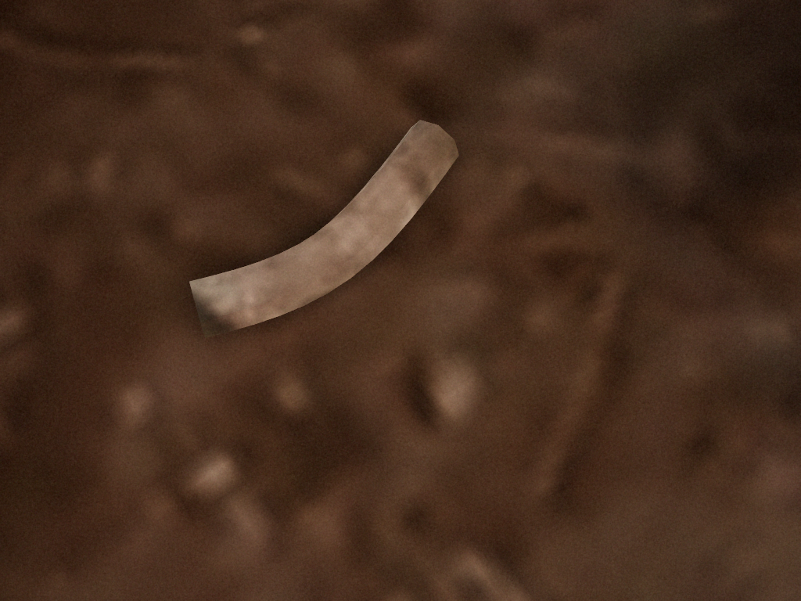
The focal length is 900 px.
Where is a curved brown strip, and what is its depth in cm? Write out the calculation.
Position in the image: (312, 263)
Edge pixels: (201, 327), (457, 148)
Size in pixels = √((457 - 201)² + (327 - 148)²) = 312 px
Physical size ≈ 7.5 cm
Distance from the camera = focal length × physical size / size in pixels = 900 × 7.5 / 312 = 21.6 cm
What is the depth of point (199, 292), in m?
0.197
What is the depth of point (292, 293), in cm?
20.1
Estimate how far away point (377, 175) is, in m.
0.214
